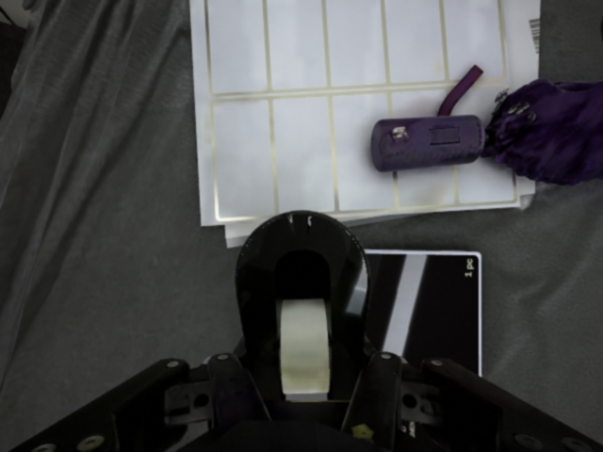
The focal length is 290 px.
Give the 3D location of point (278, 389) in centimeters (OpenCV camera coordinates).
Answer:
(-1.1, 7.7, 13.8)

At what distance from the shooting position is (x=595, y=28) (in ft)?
0.837

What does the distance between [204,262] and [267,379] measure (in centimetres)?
13.4

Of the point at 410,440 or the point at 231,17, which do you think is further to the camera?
the point at 231,17

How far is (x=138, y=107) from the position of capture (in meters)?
0.250

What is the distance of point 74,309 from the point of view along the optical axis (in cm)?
24.4

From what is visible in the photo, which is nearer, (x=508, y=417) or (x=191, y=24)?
(x=508, y=417)

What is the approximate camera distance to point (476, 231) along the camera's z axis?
0.249m

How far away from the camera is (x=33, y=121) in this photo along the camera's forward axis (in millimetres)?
234

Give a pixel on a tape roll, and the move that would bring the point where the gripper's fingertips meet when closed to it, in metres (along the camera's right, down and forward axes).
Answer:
[296, 316], offset (-0.004, -0.030, -0.042)

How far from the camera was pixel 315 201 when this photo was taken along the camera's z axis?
244 mm

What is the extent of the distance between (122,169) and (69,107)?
67 mm

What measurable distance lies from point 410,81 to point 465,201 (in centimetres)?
11.3

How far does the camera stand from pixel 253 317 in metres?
0.131

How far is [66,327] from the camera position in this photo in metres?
0.243

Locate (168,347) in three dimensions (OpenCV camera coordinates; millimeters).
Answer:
(-112, 102, 244)

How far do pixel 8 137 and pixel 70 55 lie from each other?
8.8cm

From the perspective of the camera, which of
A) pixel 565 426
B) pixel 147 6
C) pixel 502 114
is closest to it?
pixel 565 426
